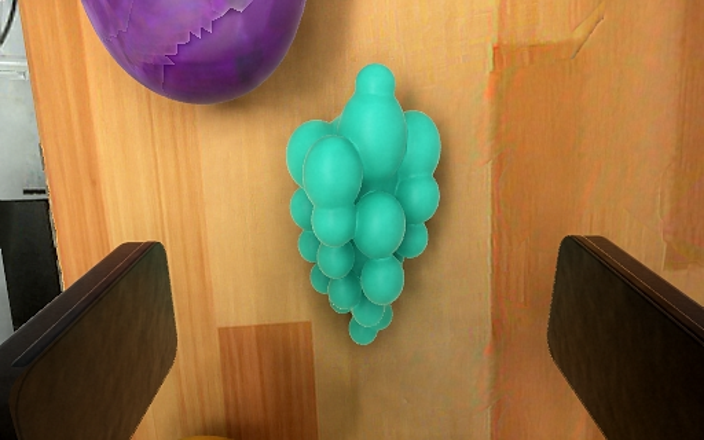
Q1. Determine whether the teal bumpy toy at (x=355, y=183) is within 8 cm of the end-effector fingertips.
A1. Yes

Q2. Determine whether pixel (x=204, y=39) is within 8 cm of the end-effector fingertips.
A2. Yes

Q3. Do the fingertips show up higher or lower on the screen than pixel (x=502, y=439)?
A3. Higher

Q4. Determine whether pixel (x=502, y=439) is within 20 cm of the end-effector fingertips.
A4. Yes

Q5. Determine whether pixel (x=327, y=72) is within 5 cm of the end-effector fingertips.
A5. No

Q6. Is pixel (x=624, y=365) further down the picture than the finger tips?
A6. Yes

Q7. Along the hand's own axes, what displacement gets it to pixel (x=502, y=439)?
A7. Right 5.3 cm, down 9.1 cm and forward 6.0 cm

